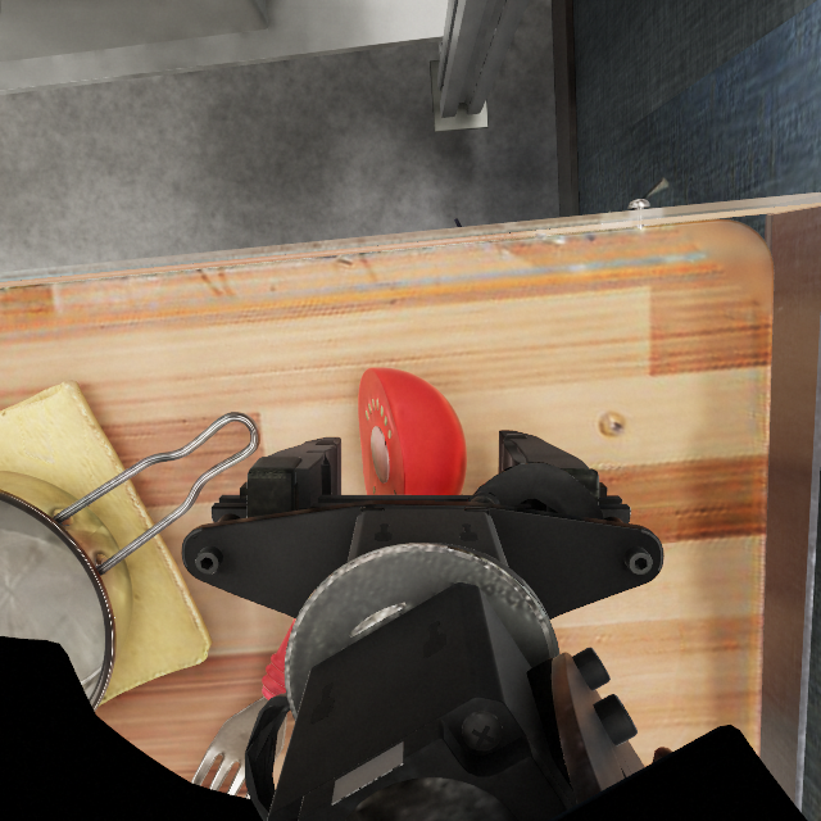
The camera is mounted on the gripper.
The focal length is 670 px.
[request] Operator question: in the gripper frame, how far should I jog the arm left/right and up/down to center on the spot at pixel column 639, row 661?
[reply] 8.3 centimetres right, 8.3 centimetres down
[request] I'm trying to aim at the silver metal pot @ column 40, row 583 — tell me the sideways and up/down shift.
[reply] 13.5 centimetres left, 4.8 centimetres down
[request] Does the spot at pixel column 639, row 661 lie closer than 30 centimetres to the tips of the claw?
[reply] Yes
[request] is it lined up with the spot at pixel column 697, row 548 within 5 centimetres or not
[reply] No
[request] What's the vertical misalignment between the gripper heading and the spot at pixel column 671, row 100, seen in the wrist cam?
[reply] 17.6 centimetres up
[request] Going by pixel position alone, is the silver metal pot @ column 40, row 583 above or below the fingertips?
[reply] Below
